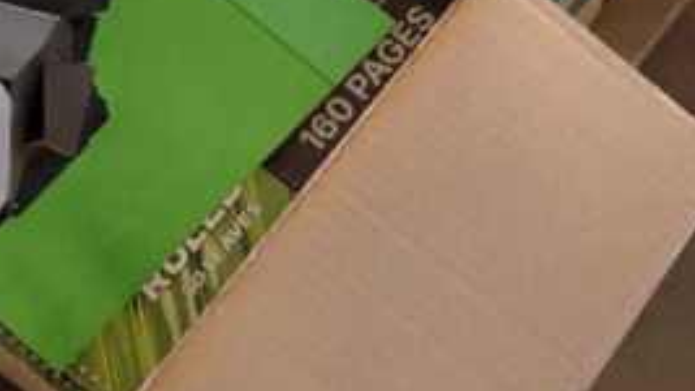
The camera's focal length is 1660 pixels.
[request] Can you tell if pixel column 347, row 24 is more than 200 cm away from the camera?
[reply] No
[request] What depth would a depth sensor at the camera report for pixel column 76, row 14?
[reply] About 65.4 cm
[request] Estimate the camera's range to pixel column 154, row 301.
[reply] About 86.6 cm
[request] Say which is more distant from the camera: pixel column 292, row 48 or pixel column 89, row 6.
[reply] Pixel column 292, row 48
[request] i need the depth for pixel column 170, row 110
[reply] About 89.7 cm
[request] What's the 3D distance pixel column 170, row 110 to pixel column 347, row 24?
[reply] About 10.7 cm
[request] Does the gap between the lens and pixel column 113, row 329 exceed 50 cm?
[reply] Yes
